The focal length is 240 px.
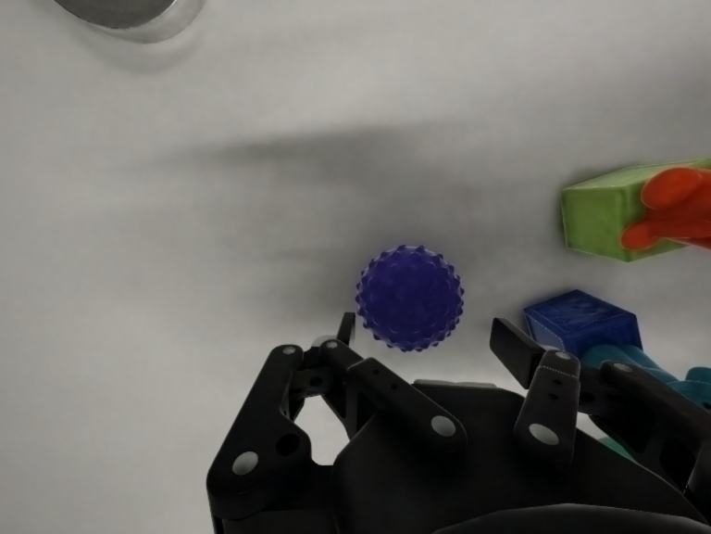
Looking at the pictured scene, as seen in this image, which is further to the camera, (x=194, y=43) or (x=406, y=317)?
(x=194, y=43)

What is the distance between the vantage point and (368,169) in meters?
0.211

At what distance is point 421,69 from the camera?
0.188 meters

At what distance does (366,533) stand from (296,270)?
210 mm

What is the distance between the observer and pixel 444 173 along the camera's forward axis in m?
0.209

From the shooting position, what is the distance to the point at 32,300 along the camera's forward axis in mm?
271

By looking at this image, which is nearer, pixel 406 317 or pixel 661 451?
pixel 661 451

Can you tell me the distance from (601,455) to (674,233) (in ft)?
0.528

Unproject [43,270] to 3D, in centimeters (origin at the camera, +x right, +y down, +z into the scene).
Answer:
(-34.0, 0.4, 25.9)

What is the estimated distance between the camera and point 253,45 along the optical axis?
19.0 centimetres

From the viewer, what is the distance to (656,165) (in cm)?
17.5

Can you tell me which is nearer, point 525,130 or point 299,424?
point 525,130

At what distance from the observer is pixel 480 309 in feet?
0.795

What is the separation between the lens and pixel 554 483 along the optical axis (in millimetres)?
56

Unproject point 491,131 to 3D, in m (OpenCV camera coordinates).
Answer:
(0.113, -0.113, 0.197)

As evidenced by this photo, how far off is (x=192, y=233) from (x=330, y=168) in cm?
15.3

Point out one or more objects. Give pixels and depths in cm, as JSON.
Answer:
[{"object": "blue block", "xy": [608, 323], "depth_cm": 18.3}, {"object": "purple spiky ball", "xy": [400, 300], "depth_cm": 15.8}, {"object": "orange toy", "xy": [684, 221], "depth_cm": 13.8}]

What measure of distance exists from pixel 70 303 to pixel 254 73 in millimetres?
320
